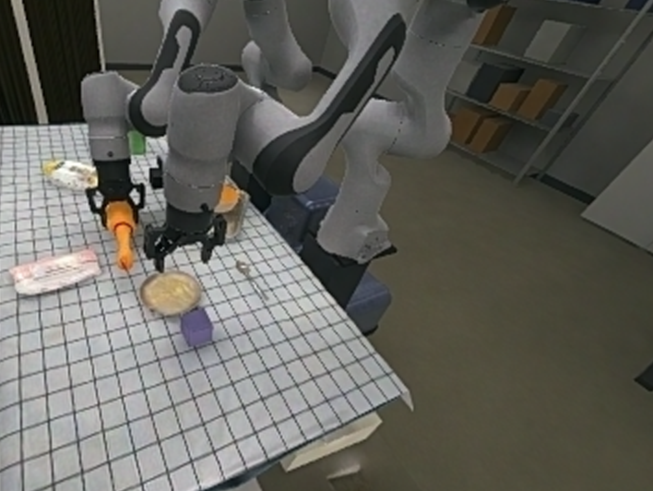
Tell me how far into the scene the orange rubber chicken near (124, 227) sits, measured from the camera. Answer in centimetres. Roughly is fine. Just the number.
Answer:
71
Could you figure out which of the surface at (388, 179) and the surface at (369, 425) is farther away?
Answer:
surface at (369, 425)
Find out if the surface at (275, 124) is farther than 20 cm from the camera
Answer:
Yes
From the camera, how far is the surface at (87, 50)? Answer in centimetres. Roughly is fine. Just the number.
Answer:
129
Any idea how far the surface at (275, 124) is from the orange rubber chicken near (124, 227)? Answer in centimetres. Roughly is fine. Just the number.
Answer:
51
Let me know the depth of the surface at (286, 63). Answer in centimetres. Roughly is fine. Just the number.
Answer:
102
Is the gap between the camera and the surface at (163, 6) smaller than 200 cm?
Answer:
Yes
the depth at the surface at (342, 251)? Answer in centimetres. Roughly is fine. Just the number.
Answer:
98
